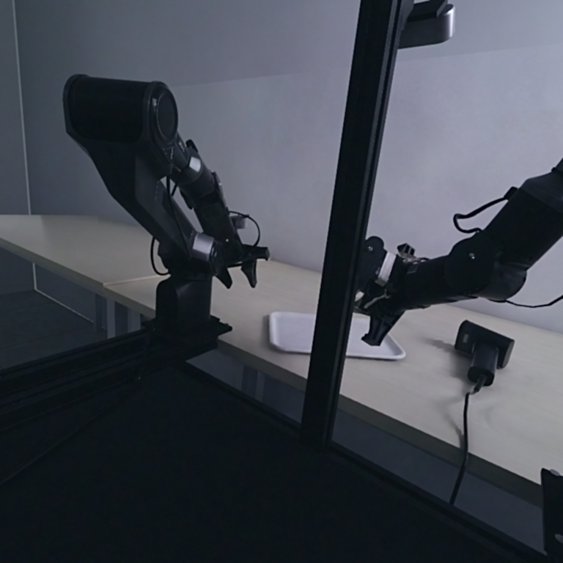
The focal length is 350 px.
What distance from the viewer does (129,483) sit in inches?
13.32

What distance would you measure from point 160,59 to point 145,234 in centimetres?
83.9

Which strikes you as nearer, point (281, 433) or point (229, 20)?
point (281, 433)

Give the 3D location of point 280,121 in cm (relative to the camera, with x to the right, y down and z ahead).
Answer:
(-0.4, -61.2, 132.1)

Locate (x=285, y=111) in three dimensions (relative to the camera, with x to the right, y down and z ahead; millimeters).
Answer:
(15, -639, 1302)

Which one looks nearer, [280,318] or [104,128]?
[104,128]

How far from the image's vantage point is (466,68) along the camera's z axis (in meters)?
0.953

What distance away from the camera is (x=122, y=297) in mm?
844

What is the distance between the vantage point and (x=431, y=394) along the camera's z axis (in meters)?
0.550

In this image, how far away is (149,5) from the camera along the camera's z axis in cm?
164.0

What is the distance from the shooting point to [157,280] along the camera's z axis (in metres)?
0.994

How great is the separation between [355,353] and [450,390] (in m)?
0.164

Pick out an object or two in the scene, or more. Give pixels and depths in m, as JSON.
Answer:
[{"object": "black barcode scanner", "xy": [479, 337], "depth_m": 0.682}, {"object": "black scanner cable", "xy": [460, 473], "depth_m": 0.401}]

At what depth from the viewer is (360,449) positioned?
1330 mm

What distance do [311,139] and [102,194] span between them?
1483 mm

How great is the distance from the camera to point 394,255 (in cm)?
44.7

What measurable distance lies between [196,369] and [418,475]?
40.86 inches

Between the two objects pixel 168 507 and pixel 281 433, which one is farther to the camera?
pixel 281 433
